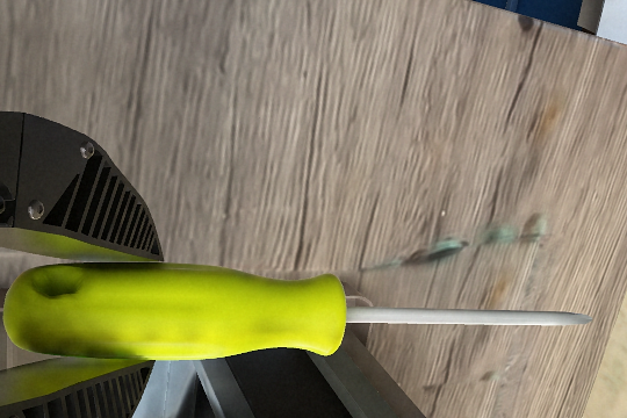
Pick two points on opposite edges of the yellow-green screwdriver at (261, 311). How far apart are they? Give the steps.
Actual size ≈ 17.3 cm
Edge pixels: (3, 311), (566, 311)
Size in the image = 566 − 3 = 563 px
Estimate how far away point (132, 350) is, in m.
0.166
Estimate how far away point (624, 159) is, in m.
0.445
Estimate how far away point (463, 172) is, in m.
0.385
